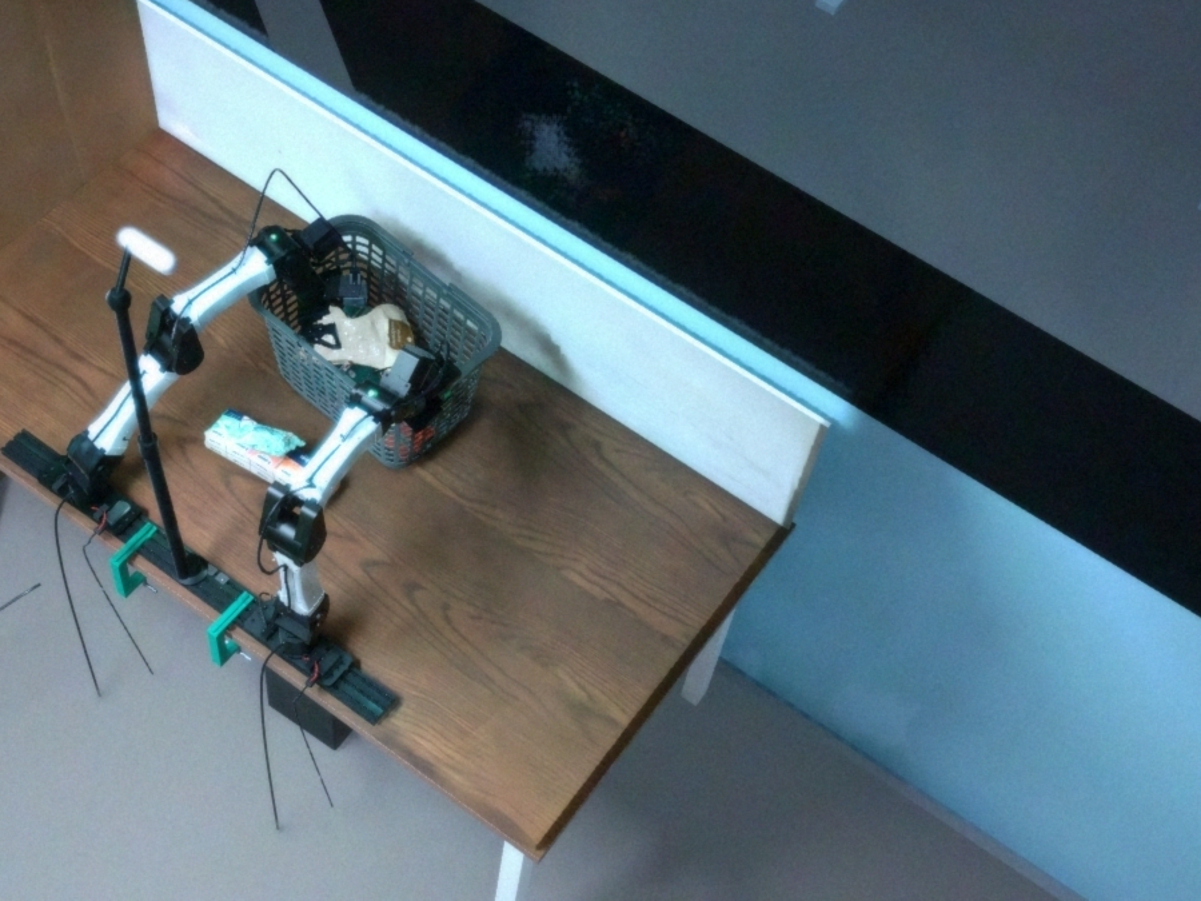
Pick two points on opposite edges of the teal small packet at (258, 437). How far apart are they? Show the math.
True size: about 11.4 cm
Opposite edges: (237, 432), (294, 447)
Size in the image = sqrt((294 - 237)^2 + (447 - 432)^2) = 59 px
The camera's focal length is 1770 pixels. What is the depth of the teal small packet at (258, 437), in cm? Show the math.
Depth = focal length * true size / size in the image = 1770 * 11.4 / 59 = 342.0 cm
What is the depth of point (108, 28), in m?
3.522
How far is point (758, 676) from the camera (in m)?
4.023
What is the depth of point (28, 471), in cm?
330.2
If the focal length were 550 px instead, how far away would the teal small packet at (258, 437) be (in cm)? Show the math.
Depth = focal length * true size / size in the image = 550 * 11.4 / 59 = 106.3 cm
